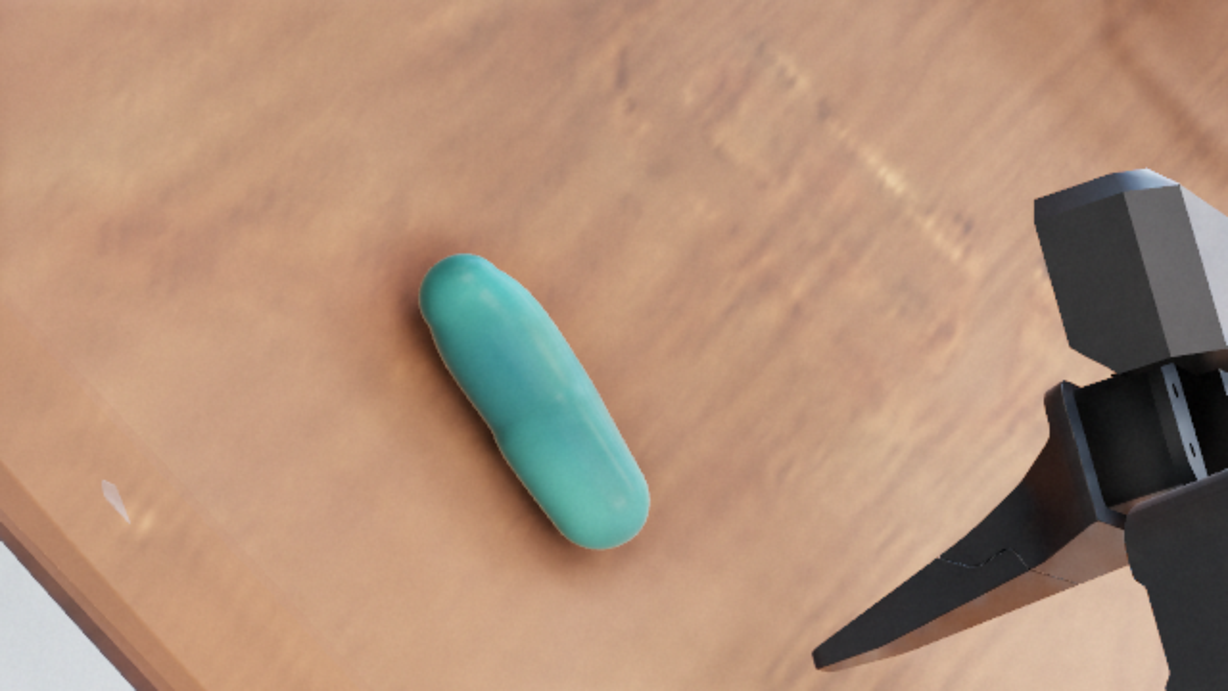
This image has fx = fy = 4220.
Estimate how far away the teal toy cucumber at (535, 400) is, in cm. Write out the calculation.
Real size ≈ 7.1 cm
Endpoints: (445, 258), (626, 543)
Apparent size = √((626 - 445)² + (543 - 258)²) = 338 px
Distance = focal length · real size / apparent size = 4220 · 7.1 / 338 = 88.6 cm
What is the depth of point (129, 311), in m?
0.87
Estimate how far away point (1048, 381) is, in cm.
98.2
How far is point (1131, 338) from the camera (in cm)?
79.7
